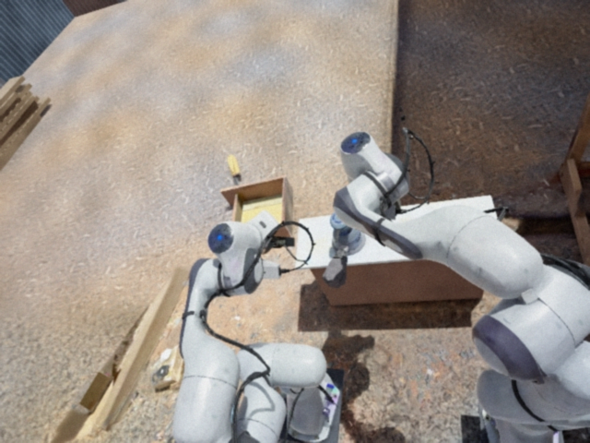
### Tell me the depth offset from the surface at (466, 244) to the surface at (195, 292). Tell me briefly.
Around 0.29 meters deeper.

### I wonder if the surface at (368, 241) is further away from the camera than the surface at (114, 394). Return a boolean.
false

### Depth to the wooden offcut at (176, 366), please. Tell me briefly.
1.63 meters or so.

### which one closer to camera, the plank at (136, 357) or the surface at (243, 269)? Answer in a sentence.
It's the surface at (243, 269).

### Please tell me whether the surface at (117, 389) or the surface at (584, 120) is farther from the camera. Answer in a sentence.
The farther one is the surface at (117, 389).

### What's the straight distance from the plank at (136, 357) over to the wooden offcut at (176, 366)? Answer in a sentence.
That's roughly 0.27 meters.

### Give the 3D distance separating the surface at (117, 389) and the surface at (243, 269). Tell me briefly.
Estimated: 1.28 meters.

